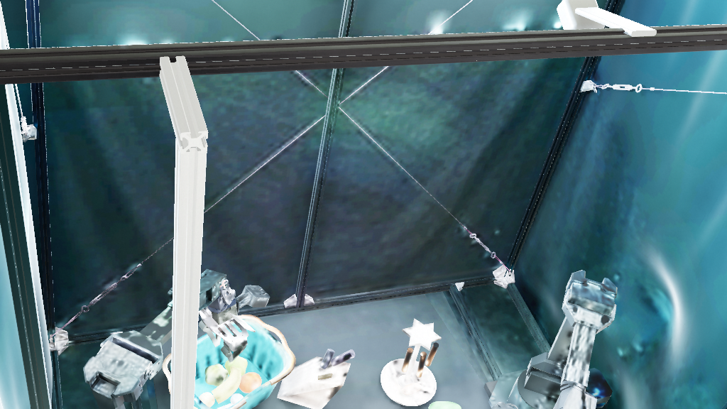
Estimate depth: the white star-topped stand at (x=415, y=334). Answer in cm. Reply in plain English.
=> In camera coordinates, the white star-topped stand at (x=415, y=334) has a depth of 195 cm.
Seen from the camera, which is farther off, the spot at (x=233, y=297) or the spot at (x=234, y=68)? Reply in plain English.
=> Measured from the camera, the farther of the spot at (x=233, y=297) and the spot at (x=234, y=68) is the spot at (x=233, y=297).
Quick check: how far is the off-white wedge-shaped block at (x=302, y=389) from the spot at (x=35, y=64)? Answer in cm. Reply in plain English.
=> As the crow flies, the off-white wedge-shaped block at (x=302, y=389) to the spot at (x=35, y=64) is 141 cm.
how far is it the white star-topped stand at (x=415, y=334) to the yellow banana at (x=232, y=385)
Answer in cm. Reply in plain English.
=> The distance of the white star-topped stand at (x=415, y=334) from the yellow banana at (x=232, y=385) is about 43 cm.
Which one is deeper in the image, the yellow banana at (x=232, y=385) or the spot at (x=559, y=401)? Reply in plain English.
=> Given the spot at (x=559, y=401) and the yellow banana at (x=232, y=385), the farther one from the lens is the yellow banana at (x=232, y=385).
Who is nearer to the camera, the off-white wedge-shaped block at (x=302, y=389) or the spot at (x=35, y=64)? Reply in plain English.
=> Of the two, the off-white wedge-shaped block at (x=302, y=389) and the spot at (x=35, y=64), the one nearest the camera is the spot at (x=35, y=64).
